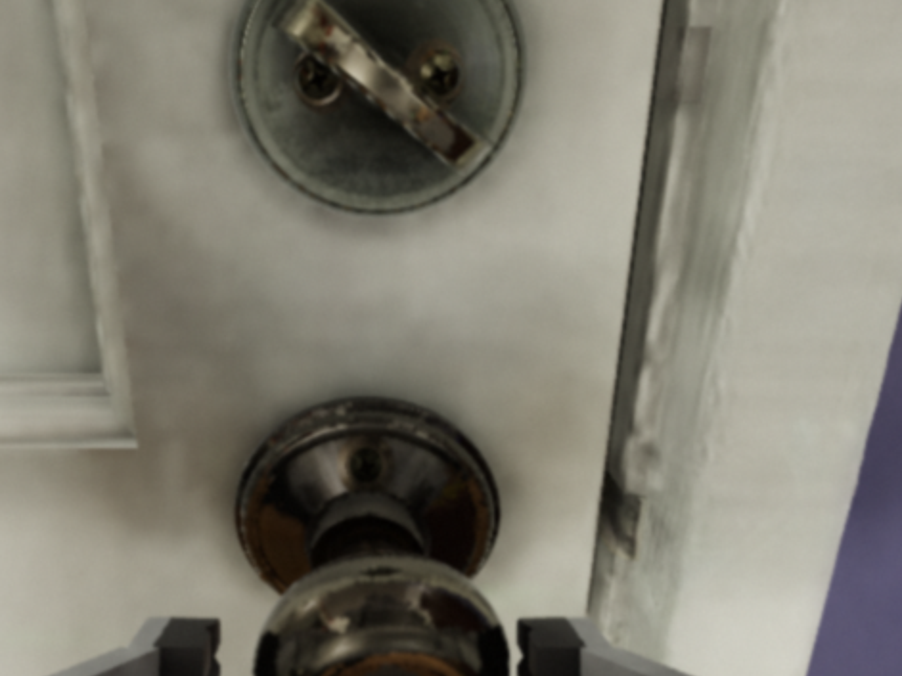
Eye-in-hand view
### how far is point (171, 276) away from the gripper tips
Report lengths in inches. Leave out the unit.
3.7

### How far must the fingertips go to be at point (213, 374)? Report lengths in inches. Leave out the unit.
2.8

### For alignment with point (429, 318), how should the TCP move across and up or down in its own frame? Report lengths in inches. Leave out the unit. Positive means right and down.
[+0.6, -2.7]

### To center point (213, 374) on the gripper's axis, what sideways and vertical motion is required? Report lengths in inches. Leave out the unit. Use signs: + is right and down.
[-1.5, -2.2]

